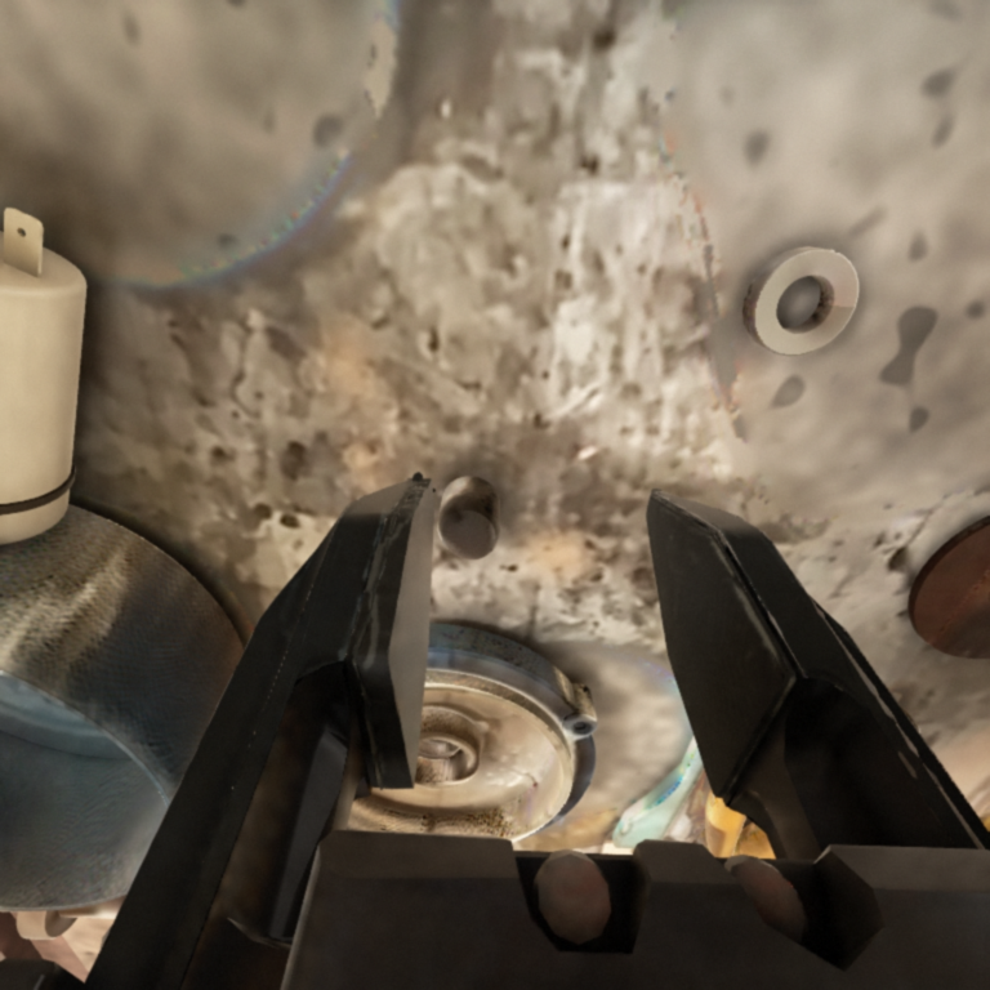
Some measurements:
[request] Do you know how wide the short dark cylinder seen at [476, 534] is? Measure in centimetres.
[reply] 1.6 cm
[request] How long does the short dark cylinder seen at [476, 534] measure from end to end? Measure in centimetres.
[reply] 2.3 cm
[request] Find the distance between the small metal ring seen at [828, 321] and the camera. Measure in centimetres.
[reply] 11.4 cm
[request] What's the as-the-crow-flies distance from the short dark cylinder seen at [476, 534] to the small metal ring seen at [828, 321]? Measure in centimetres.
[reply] 9.5 cm
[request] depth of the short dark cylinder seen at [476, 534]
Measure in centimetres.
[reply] 13.1 cm
